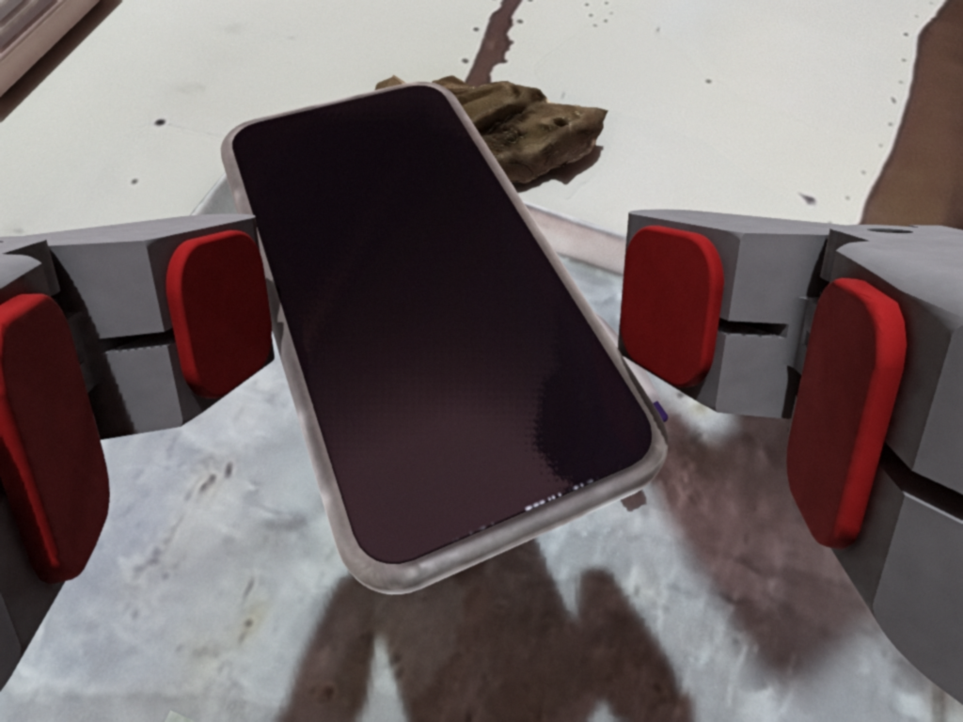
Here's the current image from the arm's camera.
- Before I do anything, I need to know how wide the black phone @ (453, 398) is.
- about 7.6 cm
